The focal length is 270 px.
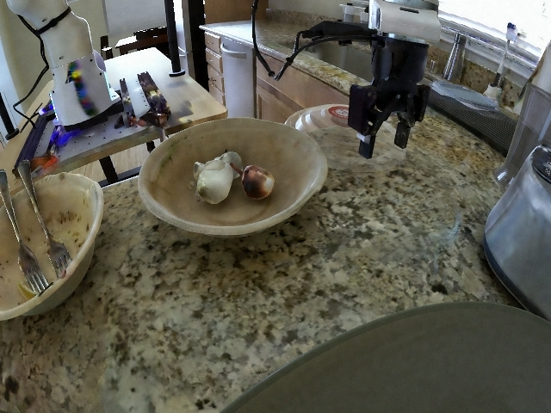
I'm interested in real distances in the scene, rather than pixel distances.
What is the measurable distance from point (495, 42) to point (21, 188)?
1516 millimetres

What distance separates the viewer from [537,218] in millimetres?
171

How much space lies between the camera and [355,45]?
3.934 ft

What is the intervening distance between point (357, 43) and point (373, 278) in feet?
4.561

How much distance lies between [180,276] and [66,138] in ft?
1.858

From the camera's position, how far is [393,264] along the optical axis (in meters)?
0.260

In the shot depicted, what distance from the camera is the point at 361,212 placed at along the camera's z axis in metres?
0.314

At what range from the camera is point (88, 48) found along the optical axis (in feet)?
1.399

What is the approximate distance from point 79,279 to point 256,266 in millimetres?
180

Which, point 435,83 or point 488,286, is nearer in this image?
point 488,286

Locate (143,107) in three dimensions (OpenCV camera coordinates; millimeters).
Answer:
(-347, -261, 627)

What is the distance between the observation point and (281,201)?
0.322 m

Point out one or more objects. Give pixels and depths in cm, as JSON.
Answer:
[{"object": "shallot", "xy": [254, 183], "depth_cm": 30.2}, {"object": "long-handled brush", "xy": [510, 27], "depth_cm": 50.4}, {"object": "white lumpy ornament", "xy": [216, 183], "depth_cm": 29.1}, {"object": "shiny silver cylinder", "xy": [451, 65], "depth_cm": 80.2}]

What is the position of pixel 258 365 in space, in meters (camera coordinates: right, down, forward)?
(-0.013, 0.125, 0.190)

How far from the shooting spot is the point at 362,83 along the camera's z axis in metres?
0.675

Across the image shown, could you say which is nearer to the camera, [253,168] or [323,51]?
[253,168]

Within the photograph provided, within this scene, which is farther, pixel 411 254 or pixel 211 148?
pixel 211 148

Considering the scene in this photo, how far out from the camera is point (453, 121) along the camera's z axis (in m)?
0.539
